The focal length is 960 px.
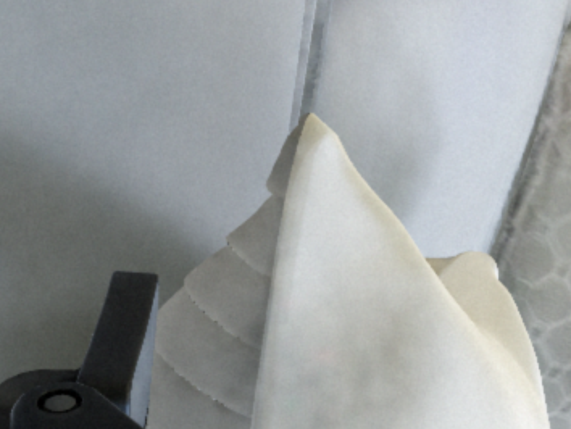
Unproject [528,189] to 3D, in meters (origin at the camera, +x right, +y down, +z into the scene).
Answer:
(0.247, -0.025, 0.986)

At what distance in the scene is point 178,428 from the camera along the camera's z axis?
177mm

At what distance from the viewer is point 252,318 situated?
160 mm

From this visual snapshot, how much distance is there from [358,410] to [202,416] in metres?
0.03

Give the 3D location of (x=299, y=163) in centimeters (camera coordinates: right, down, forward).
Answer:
(0.2, -0.8, 15.5)

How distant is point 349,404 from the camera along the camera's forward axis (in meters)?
0.16

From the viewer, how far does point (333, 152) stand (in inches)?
6.46

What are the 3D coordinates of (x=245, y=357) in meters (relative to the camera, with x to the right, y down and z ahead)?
(-0.007, 0.024, 0.162)

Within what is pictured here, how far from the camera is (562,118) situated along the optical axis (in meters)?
0.97

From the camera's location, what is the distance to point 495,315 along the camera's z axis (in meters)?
0.47

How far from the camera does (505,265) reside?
0.99m

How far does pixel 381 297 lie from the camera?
0.17 meters

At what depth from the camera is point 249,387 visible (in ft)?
0.53
